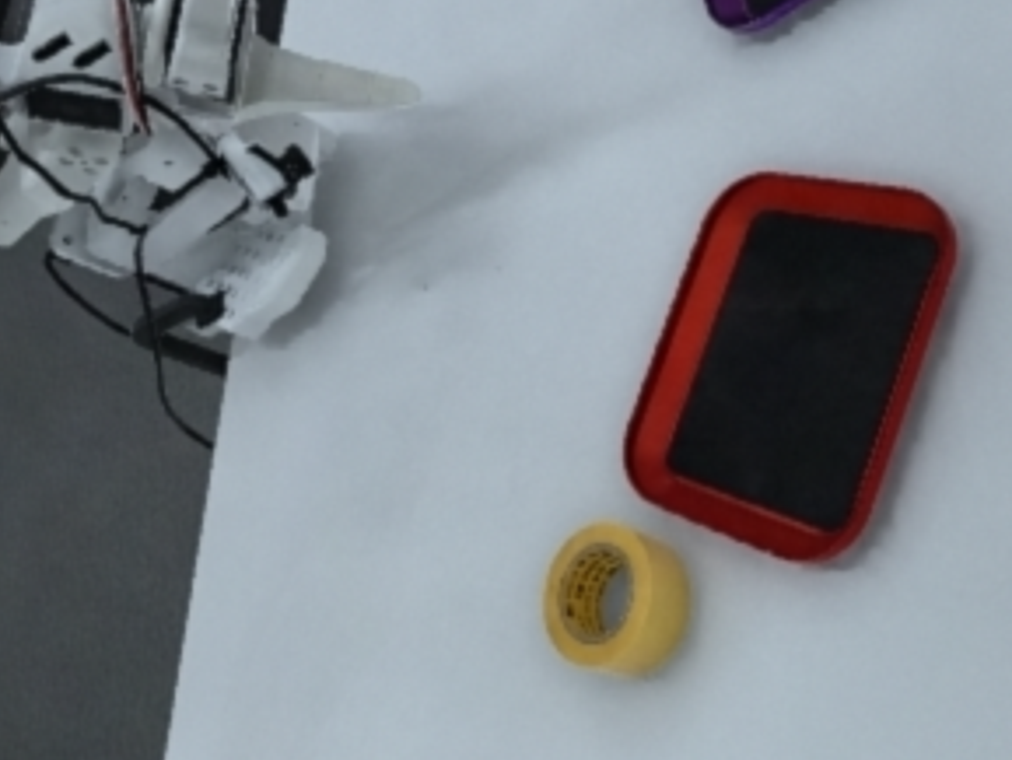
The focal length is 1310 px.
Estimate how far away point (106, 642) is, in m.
2.03
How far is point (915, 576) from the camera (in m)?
0.33
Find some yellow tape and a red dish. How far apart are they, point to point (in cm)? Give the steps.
Yellow tape: at (667, 604), depth ≈ 37.3 cm
Red dish: at (768, 432), depth ≈ 38.0 cm
Gap across the image ≈ 5.6 cm
Depth gap = 38.0 − 37.3 = 0.7 cm
Distance = √(gap across the image² + depth gap²) = √(5.6² + 0.7²) = 5.6 cm
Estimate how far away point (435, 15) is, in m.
0.61
